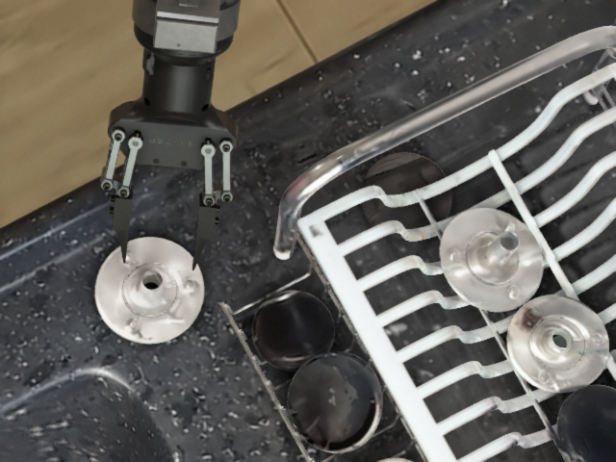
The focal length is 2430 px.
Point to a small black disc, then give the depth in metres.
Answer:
(278,341), 1.806 metres

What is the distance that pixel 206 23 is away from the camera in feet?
5.267

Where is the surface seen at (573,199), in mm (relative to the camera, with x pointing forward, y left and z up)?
(1828, -199, 24)

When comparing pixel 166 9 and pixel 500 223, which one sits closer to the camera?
pixel 166 9

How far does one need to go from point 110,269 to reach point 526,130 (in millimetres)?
333

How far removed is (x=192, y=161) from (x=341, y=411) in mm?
214

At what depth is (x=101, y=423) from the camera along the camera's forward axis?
1859mm

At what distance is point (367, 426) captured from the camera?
176.9cm

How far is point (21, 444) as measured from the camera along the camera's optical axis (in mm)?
1835

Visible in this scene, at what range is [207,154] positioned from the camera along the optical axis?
5.690 ft

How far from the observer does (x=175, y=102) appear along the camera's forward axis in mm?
1706

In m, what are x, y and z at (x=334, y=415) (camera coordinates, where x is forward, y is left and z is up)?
(1.778, -0.019, -0.135)

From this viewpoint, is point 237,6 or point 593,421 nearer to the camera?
point 237,6

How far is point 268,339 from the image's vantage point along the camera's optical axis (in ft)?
5.927

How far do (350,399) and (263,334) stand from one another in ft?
0.283

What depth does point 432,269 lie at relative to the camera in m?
1.806

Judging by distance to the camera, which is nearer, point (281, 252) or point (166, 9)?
point (166, 9)

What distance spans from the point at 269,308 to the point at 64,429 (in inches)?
7.30
